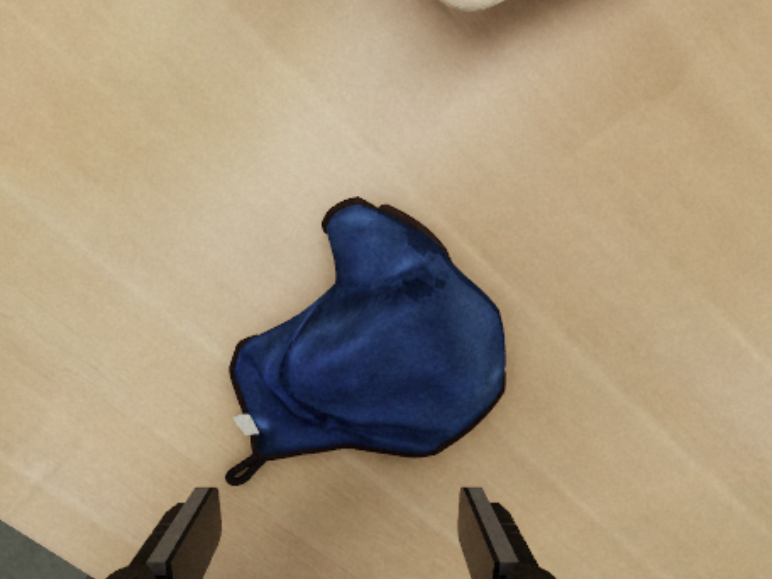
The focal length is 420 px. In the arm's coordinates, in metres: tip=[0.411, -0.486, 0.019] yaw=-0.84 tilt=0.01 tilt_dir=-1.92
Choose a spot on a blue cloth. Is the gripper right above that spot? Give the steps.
Blue cloth: pixel (402, 342)
Going straight down, the gripper lands at: (347, 392)
Gap right in the image: about 0.031 m
Gap up in the image: about 0.035 m
Image right, in the arm's axes = (cos(yaw), sin(yaw)) = (cos(-0.84), sin(-0.84)) = (0.667, -0.745)
Image up, in the arm's axes = (-sin(yaw), cos(yaw)) = (0.745, 0.667)
Move = gap right * image right + gap up * image up = 0.031 * (0.667, -0.745) + 0.035 * (0.745, 0.667) = (0.047, 0.000) m
New position = tip + move = (0.411, -0.486) + (0.047, 0.000) = (0.458, -0.486) m
Length of the move = sqrt(0.047^2 + 0.000^2) = 0.047 m
Lined up (within 0.02 m)? 0.047 >= 0.02, so no
